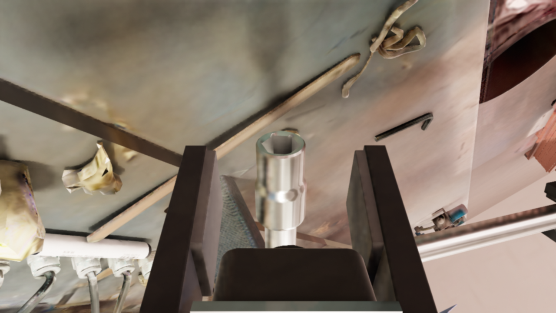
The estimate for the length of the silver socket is 0.042 meters.
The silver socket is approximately 0.021 meters in width.
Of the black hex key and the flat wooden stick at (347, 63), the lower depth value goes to the flat wooden stick.
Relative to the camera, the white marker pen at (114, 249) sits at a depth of 0.347 meters.
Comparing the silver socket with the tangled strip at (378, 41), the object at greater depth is the tangled strip.
